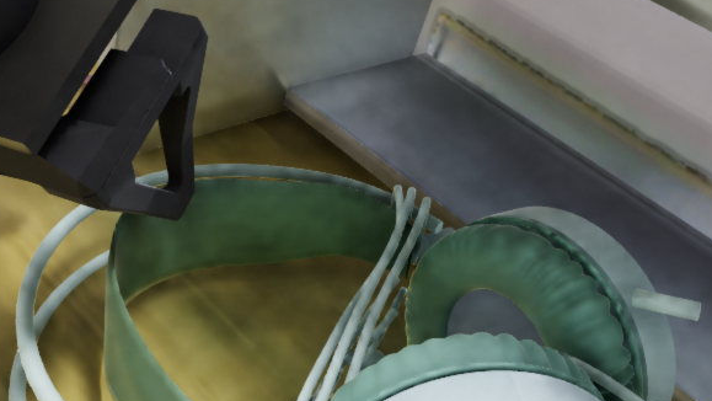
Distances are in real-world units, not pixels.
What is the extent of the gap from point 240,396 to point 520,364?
0.416 feet

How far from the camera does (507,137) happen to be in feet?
1.600

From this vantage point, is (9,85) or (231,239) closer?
(9,85)

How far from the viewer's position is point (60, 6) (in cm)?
21.1

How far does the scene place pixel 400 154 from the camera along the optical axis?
43.6 centimetres

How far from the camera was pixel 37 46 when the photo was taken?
0.205 metres

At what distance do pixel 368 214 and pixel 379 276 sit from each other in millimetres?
53

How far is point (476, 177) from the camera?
439mm

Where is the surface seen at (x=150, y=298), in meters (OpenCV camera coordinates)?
(-0.086, 0.041, 0.328)

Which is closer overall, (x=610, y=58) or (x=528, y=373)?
(x=528, y=373)

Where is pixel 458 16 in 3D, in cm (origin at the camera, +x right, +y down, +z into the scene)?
(7.3, -13.3, 57.1)

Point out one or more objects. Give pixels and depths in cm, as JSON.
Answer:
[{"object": "green headphones", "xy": [584, 342], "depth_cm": 25.1}]

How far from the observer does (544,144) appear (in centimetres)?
49.4

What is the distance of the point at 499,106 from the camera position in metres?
0.519

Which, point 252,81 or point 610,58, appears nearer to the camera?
point 252,81

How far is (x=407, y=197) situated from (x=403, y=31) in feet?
0.731

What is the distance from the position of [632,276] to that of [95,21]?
0.188 metres

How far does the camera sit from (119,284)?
30.0 centimetres
